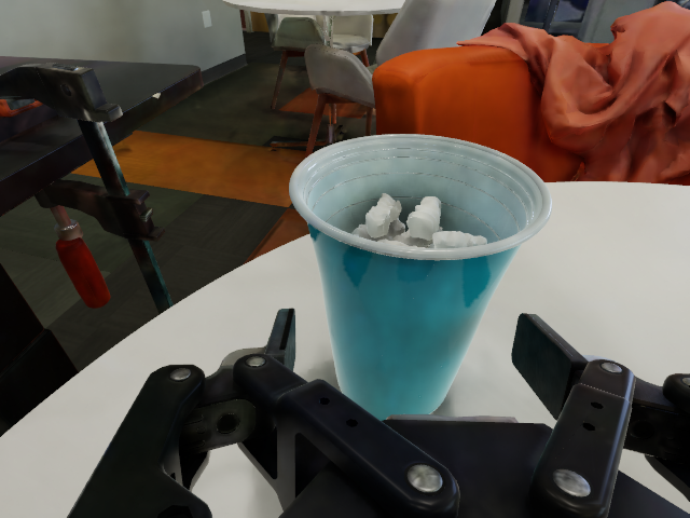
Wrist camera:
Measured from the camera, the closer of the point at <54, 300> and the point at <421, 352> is the point at <421, 352>.
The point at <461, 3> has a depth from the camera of 1443 mm.
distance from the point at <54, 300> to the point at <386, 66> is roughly 1308 mm
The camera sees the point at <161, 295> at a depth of 378 mm.
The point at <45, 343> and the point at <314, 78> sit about 1665 mm from each other.
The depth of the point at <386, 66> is 701 mm.
